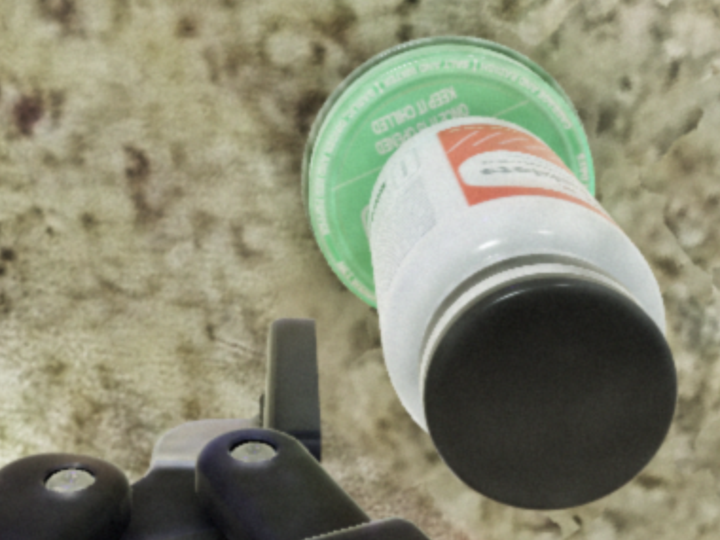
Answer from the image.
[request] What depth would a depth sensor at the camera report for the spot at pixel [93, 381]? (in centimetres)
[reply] 30.5 cm.
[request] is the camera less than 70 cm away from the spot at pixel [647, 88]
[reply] Yes.
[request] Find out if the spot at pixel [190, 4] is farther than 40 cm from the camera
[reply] No.
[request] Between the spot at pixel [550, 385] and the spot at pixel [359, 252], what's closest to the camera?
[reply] The spot at pixel [550, 385].
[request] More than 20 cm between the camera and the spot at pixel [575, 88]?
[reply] Yes.
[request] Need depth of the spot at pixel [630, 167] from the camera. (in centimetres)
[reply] 29.0 cm.
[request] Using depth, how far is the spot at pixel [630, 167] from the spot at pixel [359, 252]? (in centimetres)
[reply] 7.4 cm.
